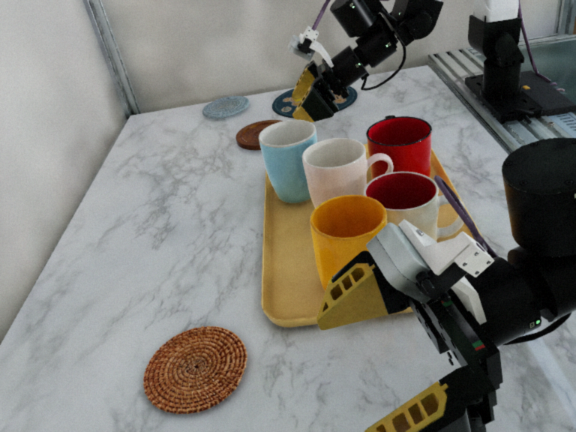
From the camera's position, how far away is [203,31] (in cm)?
114.8

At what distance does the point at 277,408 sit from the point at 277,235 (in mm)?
266

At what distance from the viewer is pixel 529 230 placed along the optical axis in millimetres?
323

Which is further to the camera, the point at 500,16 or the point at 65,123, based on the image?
the point at 65,123

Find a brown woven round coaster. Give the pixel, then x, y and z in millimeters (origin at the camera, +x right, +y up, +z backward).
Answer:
(208, 364), at (-83, -155, -522)

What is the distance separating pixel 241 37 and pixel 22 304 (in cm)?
76.0

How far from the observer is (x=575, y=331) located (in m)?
0.487

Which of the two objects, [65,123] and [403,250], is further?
[65,123]

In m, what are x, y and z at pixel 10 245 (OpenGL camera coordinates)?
(-0.378, -0.040, -0.679)

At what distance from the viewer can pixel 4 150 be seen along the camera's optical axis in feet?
2.302

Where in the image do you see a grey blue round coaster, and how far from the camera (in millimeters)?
(211,109), 1104 millimeters

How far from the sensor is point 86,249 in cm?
74.3

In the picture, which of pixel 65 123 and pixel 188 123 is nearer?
pixel 65 123

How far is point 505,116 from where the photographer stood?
842mm

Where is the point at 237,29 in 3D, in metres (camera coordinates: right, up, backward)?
(-0.117, 0.429, -1.150)

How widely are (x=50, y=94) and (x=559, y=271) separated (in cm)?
82.7

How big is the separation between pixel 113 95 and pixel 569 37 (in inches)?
41.63

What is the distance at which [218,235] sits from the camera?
718mm

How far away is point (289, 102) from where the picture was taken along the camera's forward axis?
3.544 ft
